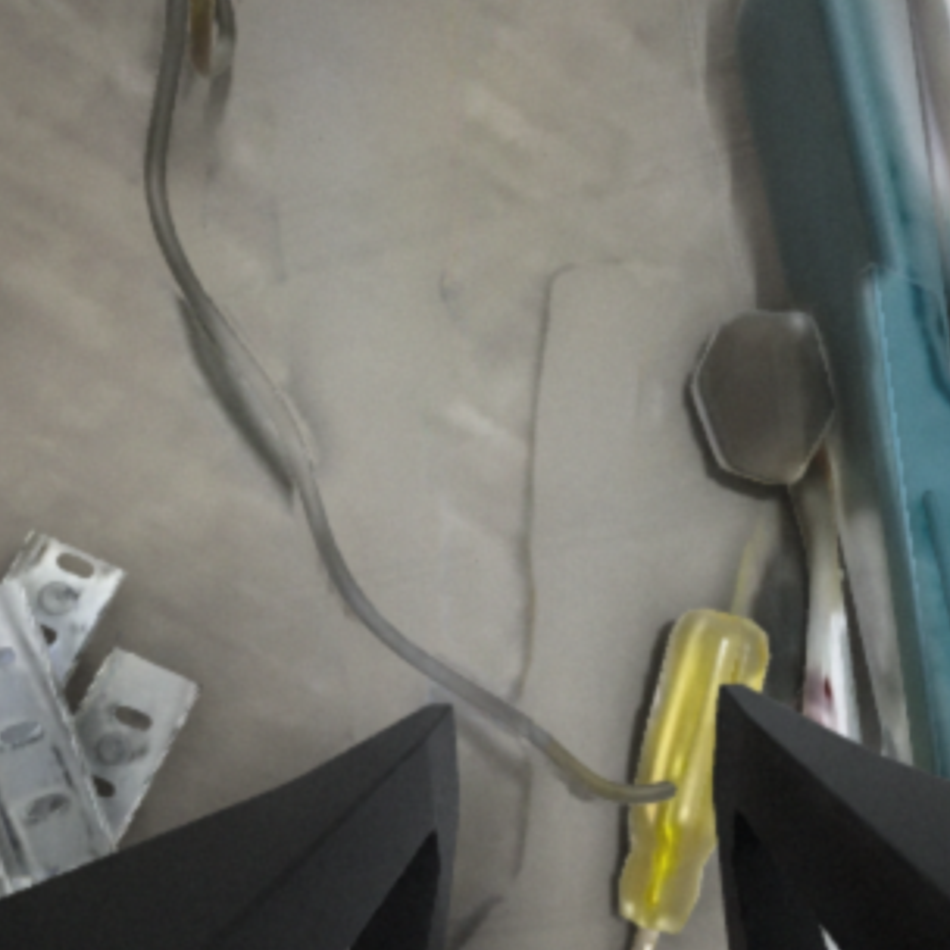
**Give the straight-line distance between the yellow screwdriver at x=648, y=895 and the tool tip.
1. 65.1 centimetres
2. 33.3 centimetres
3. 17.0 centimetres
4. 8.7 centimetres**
4. 8.7 centimetres

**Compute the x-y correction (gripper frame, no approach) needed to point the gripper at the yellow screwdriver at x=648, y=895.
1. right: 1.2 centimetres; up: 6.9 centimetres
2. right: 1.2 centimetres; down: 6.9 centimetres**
2. right: 1.2 centimetres; down: 6.9 centimetres

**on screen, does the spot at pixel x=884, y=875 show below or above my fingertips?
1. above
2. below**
2. below

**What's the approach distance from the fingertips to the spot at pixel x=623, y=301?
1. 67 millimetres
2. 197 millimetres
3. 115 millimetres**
3. 115 millimetres

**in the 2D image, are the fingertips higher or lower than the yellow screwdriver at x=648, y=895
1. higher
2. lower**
1. higher

